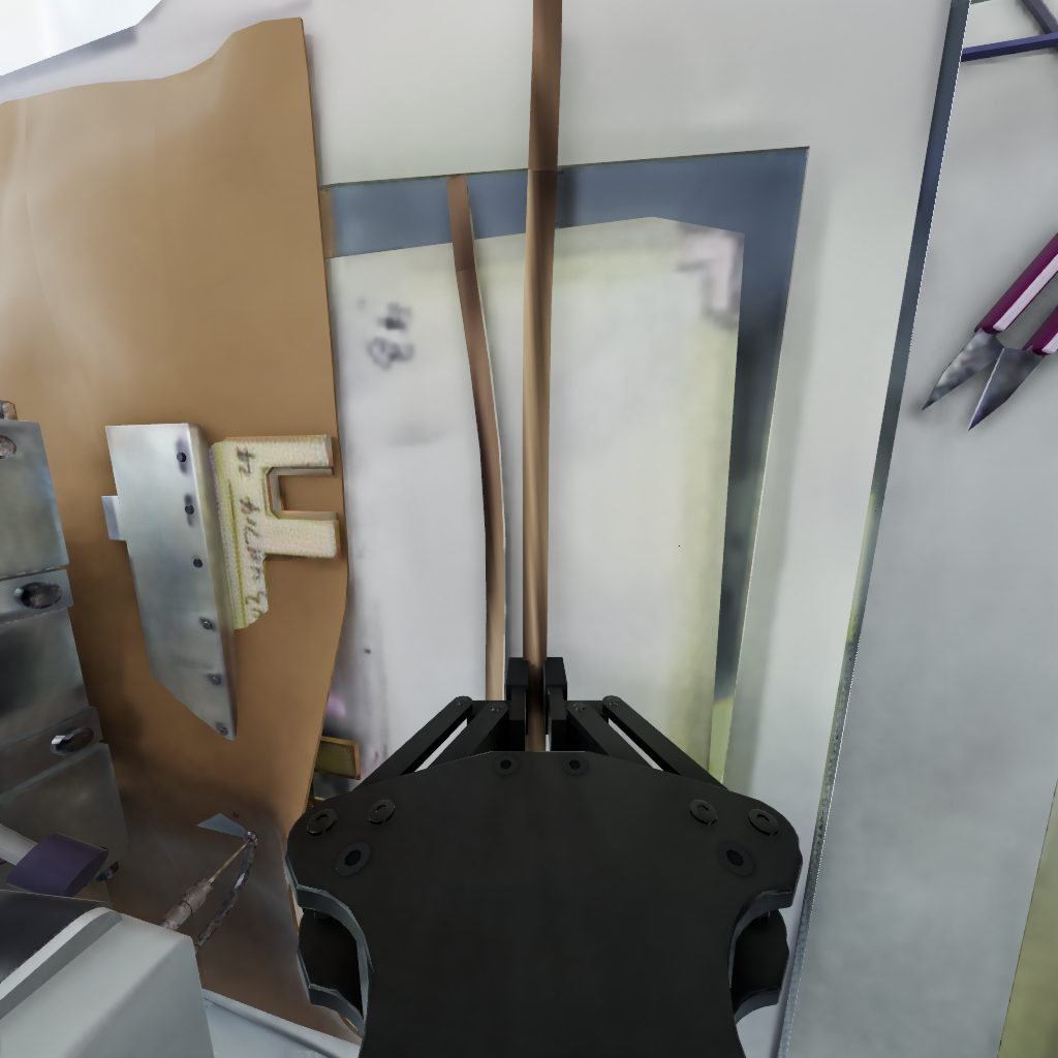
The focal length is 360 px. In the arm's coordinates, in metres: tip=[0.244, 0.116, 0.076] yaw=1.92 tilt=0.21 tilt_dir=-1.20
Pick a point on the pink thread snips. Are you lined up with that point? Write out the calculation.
Pink thread snips: pixel (1043, 266)
Spot straight below the gripper: (547, 636)
Gap right in the picture ≈ 0.166 m
Gap up in the picture ≈ 0.142 m
Picture right, in the arm's axes = (cos(yaw), sin(yaw)) = (cos(1.92), sin(1.92)) = (-0.342, 0.940)
Picture up, in the arm's axes = (-sin(yaw), cos(yaw)) = (-0.940, -0.342)
Move = gap right × picture right + gap up × picture up = 0.166 × (-0.342, 0.940) + 0.142 × (-0.940, -0.342) = (-0.190, 0.107) m
Target = tip + move = (0.244, 0.116) + (-0.190, 0.107) = (0.054, 0.223) m
Distance to move = √((-0.190)² + 0.107²) = 0.218 m
Lined up (within 0.02 m)? 0.218 ≥ 0.02, so no
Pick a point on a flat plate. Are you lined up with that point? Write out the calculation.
Flat plate: pixel (203, 547)
Spot straight below the gripper: (547, 636)
Gap right in the picture ≈ -0.170 m
Gap up in the picture ≈ 0.039 m
Picture right, in the arm's axes = (cos(yaw), sin(yaw)) = (cos(1.92), sin(1.92)) = (-0.342, 0.940)
Picture up, in the arm's axes = (-sin(yaw), cos(yaw)) = (-0.940, -0.342)
Move = gap right × picture right + gap up × picture up = -0.170 × (-0.342, 0.940) + 0.039 × (-0.940, -0.342) = (0.021, -0.173) m
Target = tip + move = (0.244, 0.116) + (0.021, -0.173) = (0.265, -0.057) m
Distance to move = √(0.021² + (-0.173)²) = 0.174 m
Lined up (within 0.02 m)? 0.174 ≥ 0.02, so no
